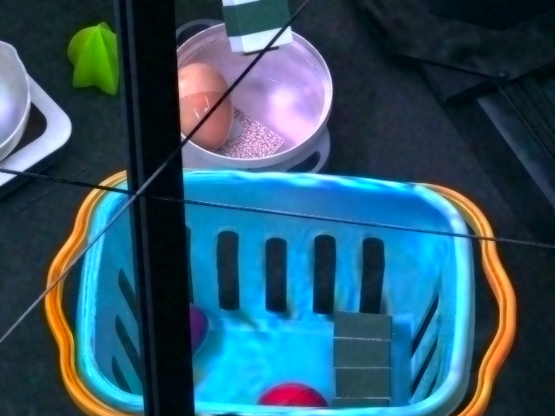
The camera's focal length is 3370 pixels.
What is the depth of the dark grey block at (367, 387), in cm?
216.6
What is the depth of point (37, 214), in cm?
227.9
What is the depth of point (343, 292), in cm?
221.3
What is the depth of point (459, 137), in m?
2.32
